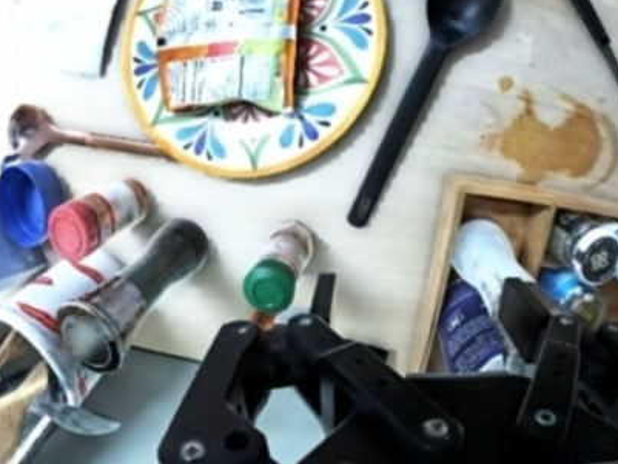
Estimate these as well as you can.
To get the food packet @ (196, 37) straight ahead of the gripper, up or down in its camera view?
Answer: Needs to go up.
From the jaws, how far left or right is the green capped jar @ (293, 238)? Roughly is fine.
Answer: Close to 3 in left.
How far apart are the jaw tips and pixel (188, 96)? Roughly is fine.
Answer: The gap is 11 in.
Work out whether, in its camera frame, the gripper shifts up or down to point straight at pixel (601, 107).
Answer: Move up in the image.
